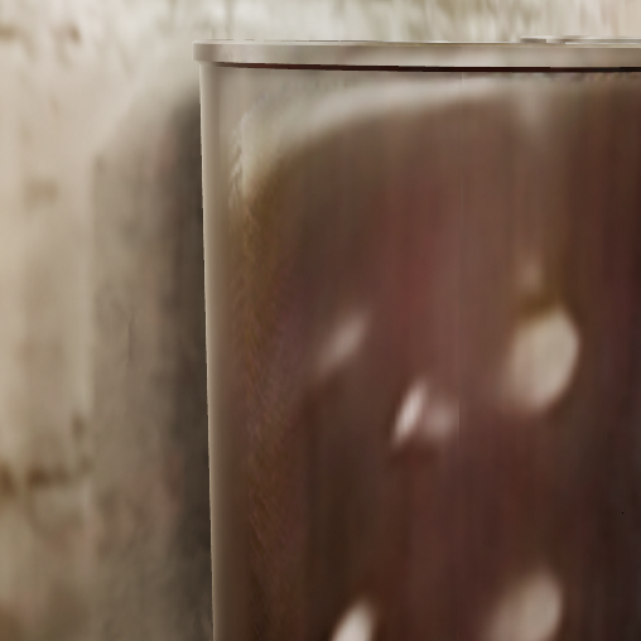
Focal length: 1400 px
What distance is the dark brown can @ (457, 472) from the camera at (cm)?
25.3
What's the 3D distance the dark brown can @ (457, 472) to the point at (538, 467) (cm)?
1.5
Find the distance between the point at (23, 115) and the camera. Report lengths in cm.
27.4
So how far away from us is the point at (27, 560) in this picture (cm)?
29.0
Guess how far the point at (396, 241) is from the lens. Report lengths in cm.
24.5
